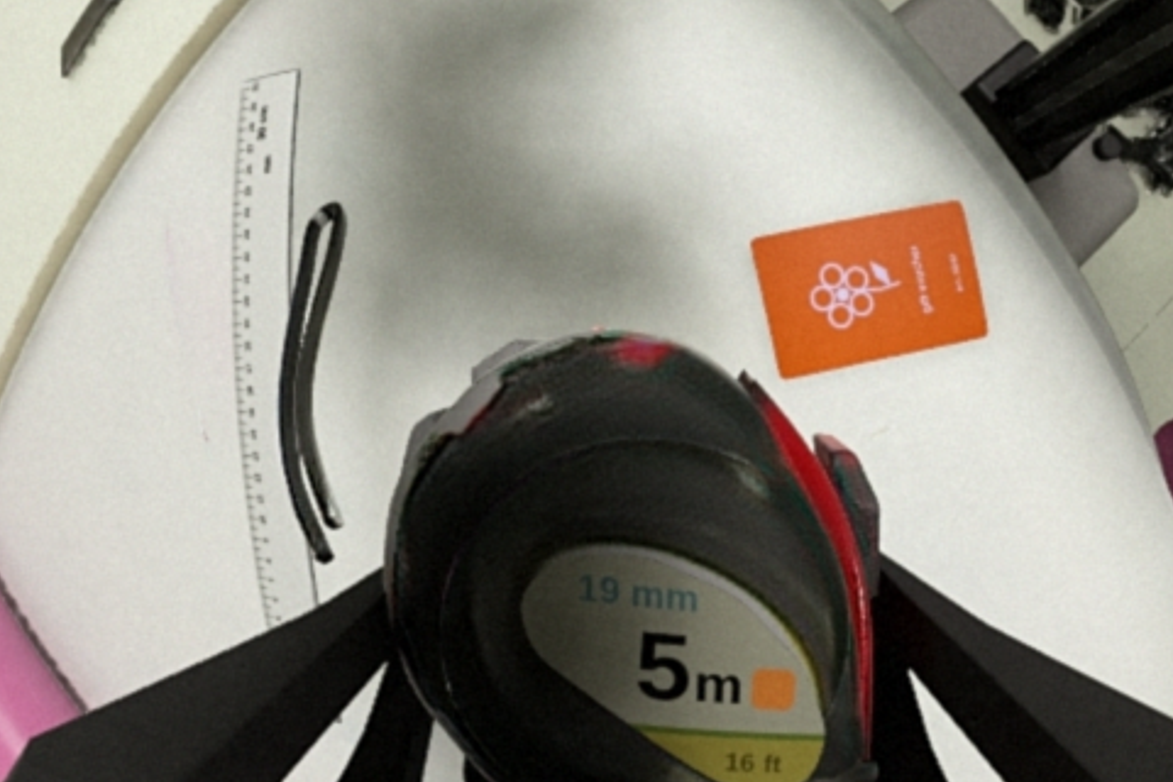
What depth would a depth sensor at the camera report for the orange card @ (885, 311), in centimeters? Format: JSON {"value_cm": 24.6}
Tell me how wide the orange card @ (885, 311) is. I need it in centimeters. Format: JSON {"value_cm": 5.5}
